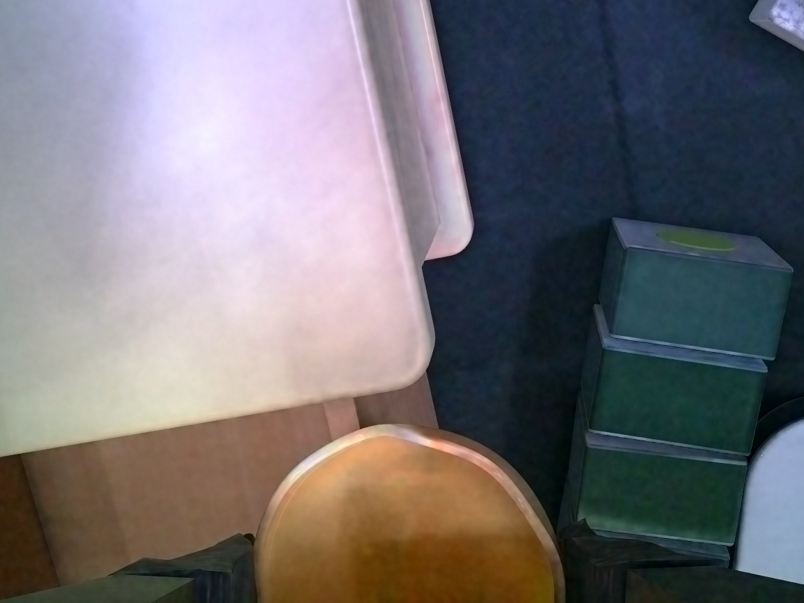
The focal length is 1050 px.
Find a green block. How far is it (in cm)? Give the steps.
Pixel: (743, 305)
Edge pixels: (601, 275), (786, 302)
Apparent size = √((786 − 601)² + (302 − 275)²) = 187 px
Physical size ≈ 4.4 cm
Depth = focal length × physical size / apparent size = 1050 × 4.4 / 187 = 24.7 cm
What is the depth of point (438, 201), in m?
0.254
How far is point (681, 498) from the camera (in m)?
0.238
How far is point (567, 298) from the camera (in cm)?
26.8
